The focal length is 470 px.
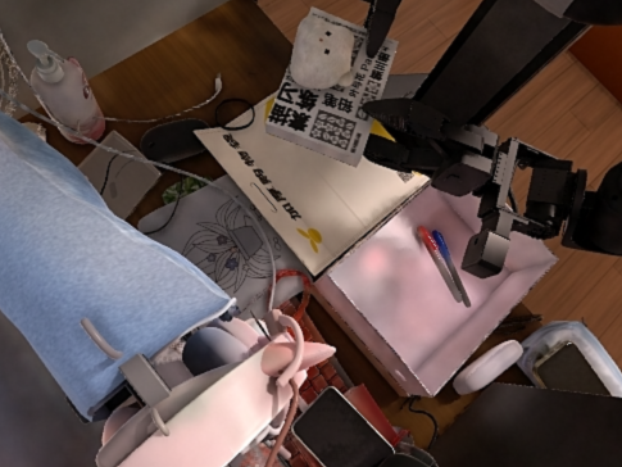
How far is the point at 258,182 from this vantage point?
0.703 meters

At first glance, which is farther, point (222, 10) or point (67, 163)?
point (222, 10)

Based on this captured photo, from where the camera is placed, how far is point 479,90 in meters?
0.876

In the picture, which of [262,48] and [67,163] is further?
[262,48]

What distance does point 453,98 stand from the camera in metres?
0.938

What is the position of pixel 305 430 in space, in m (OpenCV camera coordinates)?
(-0.009, 0.227, 0.551)

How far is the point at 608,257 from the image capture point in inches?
63.82

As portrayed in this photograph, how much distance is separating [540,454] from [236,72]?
2.190 ft

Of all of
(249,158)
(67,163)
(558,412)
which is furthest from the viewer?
(249,158)

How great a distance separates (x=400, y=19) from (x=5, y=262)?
1.760m

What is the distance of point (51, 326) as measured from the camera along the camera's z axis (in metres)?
0.223

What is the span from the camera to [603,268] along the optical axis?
160.5 cm

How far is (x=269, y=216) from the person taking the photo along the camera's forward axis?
2.190 feet

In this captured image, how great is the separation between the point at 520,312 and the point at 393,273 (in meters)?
0.215

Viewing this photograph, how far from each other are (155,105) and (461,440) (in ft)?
2.132

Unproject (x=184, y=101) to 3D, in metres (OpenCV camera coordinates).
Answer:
(-0.205, -0.211, 0.737)

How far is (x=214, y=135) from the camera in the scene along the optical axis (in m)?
0.703
